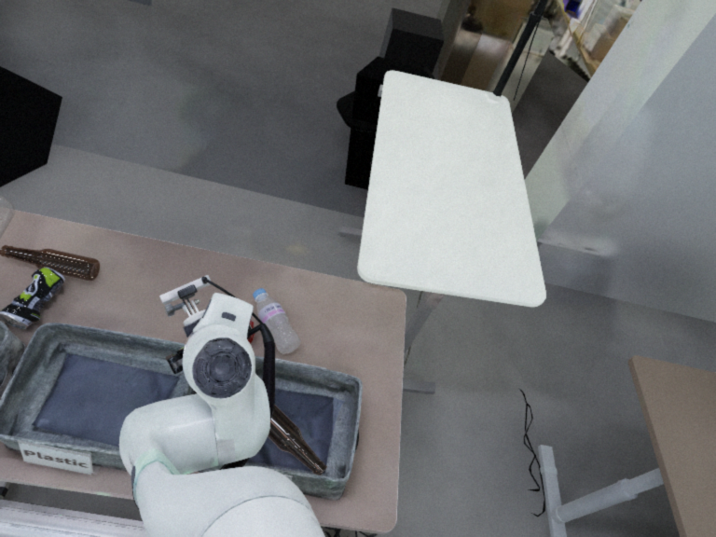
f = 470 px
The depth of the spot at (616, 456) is 2.07m.
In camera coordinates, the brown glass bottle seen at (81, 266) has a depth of 1.03m.
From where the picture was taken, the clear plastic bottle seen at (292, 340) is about 1.03m away.
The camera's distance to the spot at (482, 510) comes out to 1.80m.
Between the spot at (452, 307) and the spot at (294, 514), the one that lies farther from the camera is the spot at (452, 307).
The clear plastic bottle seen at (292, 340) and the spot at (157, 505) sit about 0.60m from each other.
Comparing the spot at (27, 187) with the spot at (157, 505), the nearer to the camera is the spot at (157, 505).
